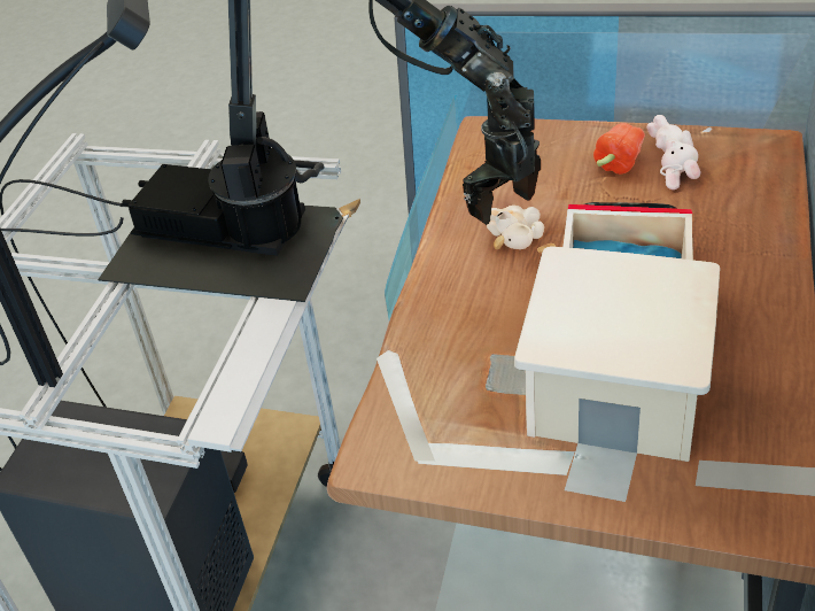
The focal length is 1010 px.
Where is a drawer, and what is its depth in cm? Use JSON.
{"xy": [666, 217], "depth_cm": 96.4}
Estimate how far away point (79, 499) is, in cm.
124.0
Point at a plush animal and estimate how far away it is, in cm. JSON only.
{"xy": [672, 136], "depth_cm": 116.6}
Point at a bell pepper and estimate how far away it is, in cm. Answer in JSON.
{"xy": [621, 152], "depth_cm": 114.4}
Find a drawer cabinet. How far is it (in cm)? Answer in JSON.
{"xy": [669, 314], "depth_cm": 84.1}
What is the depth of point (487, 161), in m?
1.069
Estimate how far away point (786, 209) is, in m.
1.074
